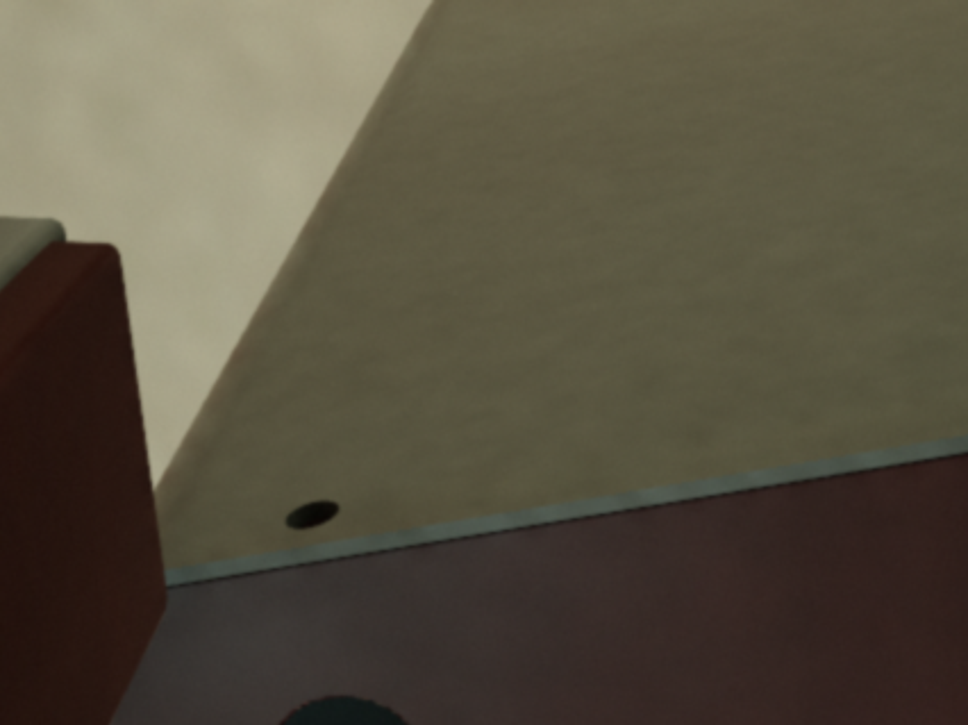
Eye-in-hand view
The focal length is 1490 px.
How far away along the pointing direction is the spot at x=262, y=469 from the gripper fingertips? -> 1.8 inches
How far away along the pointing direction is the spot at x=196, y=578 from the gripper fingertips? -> 1.2 inches
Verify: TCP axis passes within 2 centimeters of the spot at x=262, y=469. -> nope
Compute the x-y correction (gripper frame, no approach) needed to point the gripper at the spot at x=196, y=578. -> left: 1.3 inches, then down: 1.0 inches
